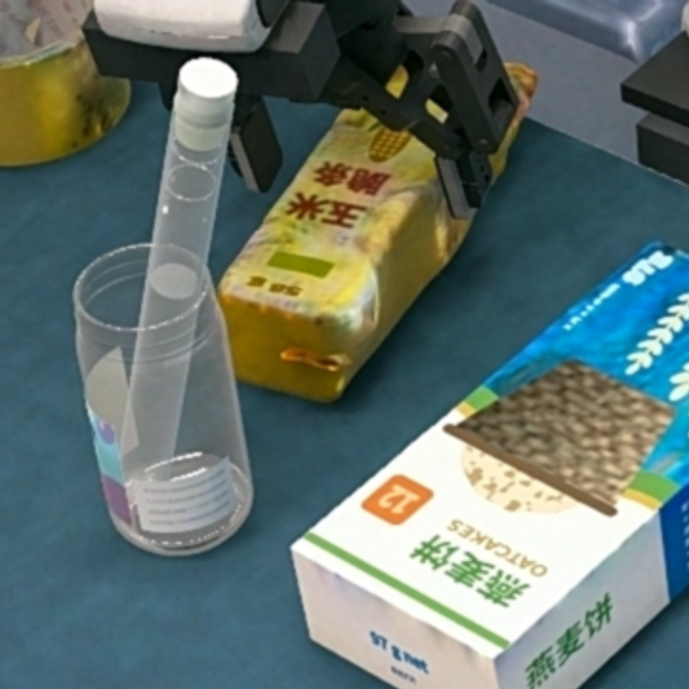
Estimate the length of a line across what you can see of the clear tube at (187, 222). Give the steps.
Physical size ≈ 2.0 cm
Edges: (156, 217), (213, 226)
Apparent size = √((213 − 156)² + (226 − 217)²) = 58 px
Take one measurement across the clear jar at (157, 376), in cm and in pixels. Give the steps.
Physical size ≈ 11.9 cm
Edges: (135, 244), (187, 555)
Apparent size = √((187 − 135)² + (555 − 244)²) = 315 px
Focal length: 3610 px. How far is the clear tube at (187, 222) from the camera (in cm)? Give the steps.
Distance = focal length × physical size ÷ apparent size = 3610 × 2.0 ÷ 58 = 124.5 cm
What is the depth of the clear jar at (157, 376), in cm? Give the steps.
Distance = focal length × physical size ÷ apparent size = 3610 × 11.9 ÷ 315 = 136.4 cm
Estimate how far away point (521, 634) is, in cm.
125.3
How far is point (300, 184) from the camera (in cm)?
144.8
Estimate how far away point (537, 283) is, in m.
1.470
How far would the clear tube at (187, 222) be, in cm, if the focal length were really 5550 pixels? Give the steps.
Distance = focal length × physical size ÷ apparent size = 5550 × 2.0 ÷ 58 = 191.4 cm
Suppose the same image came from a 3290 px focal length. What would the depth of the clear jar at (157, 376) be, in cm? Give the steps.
Distance = focal length × physical size ÷ apparent size = 3290 × 11.9 ÷ 315 = 124.3 cm
